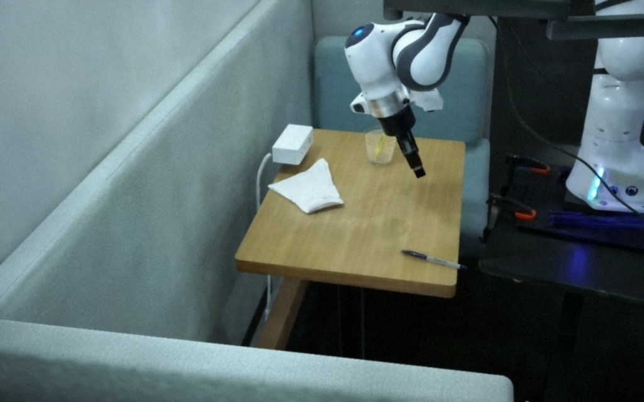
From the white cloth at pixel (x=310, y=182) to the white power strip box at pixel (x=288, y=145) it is 0.4 feet.
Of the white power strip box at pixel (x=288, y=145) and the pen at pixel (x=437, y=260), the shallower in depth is the pen.
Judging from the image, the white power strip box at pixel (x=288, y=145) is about 0.4 feet long.
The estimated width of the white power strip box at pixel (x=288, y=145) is 0.3 feet.
